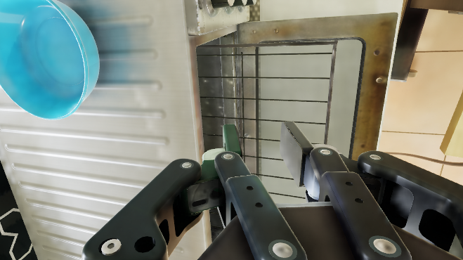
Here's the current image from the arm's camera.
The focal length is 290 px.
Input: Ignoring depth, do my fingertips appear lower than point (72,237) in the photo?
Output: no
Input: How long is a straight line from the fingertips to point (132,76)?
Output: 5.9 in
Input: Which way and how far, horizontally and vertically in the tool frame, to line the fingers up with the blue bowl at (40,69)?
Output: 7.9 in to the left, 0.4 in up
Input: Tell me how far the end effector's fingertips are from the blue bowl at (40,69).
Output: 9.7 in
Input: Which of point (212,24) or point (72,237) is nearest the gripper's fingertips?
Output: point (212,24)
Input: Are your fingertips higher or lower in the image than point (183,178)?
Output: higher
